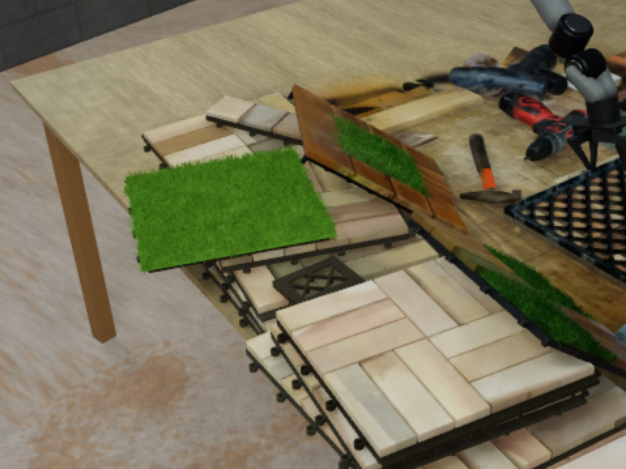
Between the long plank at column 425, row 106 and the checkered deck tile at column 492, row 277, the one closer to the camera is the checkered deck tile.
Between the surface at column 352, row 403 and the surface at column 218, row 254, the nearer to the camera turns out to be the surface at column 352, row 403.
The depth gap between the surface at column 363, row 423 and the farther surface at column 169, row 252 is 1.1 ft.
